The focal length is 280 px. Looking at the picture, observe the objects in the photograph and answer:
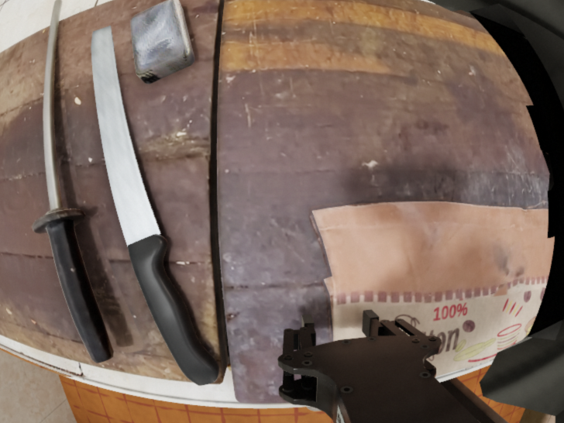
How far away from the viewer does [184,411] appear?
3.664ft

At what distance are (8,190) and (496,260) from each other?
52.6 centimetres

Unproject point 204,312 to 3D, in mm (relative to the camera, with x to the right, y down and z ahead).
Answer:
(-61, 81, 205)

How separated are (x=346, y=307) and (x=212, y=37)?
257 millimetres

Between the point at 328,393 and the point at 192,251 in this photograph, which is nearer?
the point at 328,393

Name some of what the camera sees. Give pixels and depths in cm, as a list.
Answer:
- silver bladed knife [120, 165]: 20.0 cm
- grey rounded block [155, 61]: 18.8 cm
- honing steel [79, 294]: 17.1 cm

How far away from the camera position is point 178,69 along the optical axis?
0.204 metres

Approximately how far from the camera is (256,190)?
208 mm

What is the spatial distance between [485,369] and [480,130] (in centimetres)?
175.3

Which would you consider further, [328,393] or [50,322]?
[50,322]

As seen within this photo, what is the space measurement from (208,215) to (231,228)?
0.020 m

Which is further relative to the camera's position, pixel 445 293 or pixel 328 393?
pixel 445 293

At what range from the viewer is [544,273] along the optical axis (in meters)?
0.212

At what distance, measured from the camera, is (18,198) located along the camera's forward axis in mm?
204

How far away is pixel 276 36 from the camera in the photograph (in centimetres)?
21.1

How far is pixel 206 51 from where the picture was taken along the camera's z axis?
0.680ft

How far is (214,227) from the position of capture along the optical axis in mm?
218

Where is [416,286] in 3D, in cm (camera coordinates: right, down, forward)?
(11.2, 6.3, 20.7)
